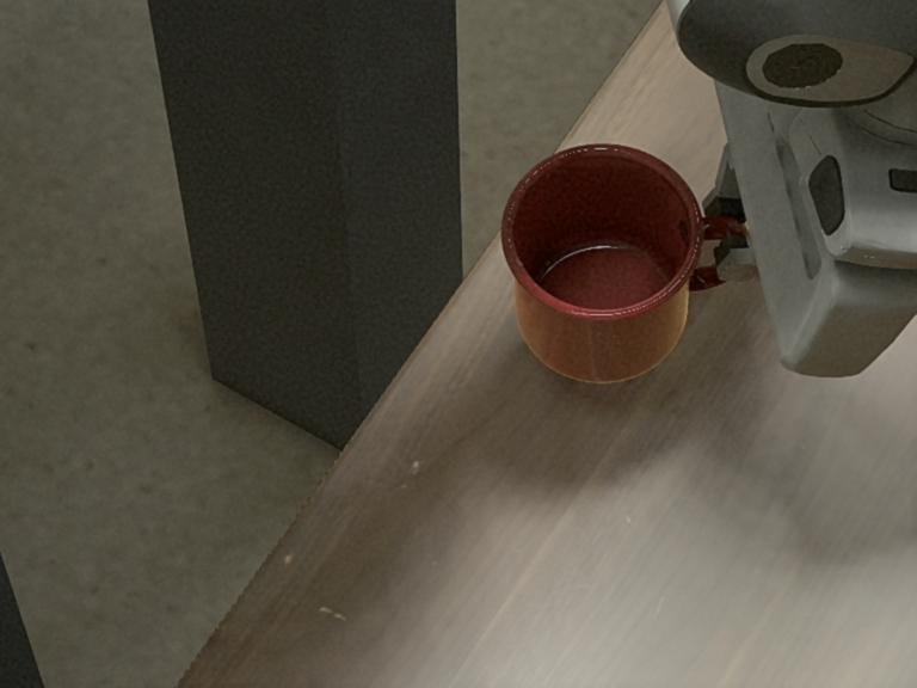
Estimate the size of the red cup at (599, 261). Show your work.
Real size ≈ 11.1 cm
Opposite edges: (531, 350), (672, 168)
Apparent size = √((672 - 531)² + (350 - 168)²) = 230 px
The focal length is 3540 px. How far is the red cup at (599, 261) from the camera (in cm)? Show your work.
Depth = focal length × real size / apparent size = 3540 × 11.1 / 230 = 170.8 cm
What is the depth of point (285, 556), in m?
1.693
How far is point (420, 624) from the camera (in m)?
1.676
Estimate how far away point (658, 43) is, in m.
1.819
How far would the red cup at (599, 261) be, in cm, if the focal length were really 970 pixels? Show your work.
Depth = focal length × real size / apparent size = 970 × 11.1 / 230 = 46.8 cm
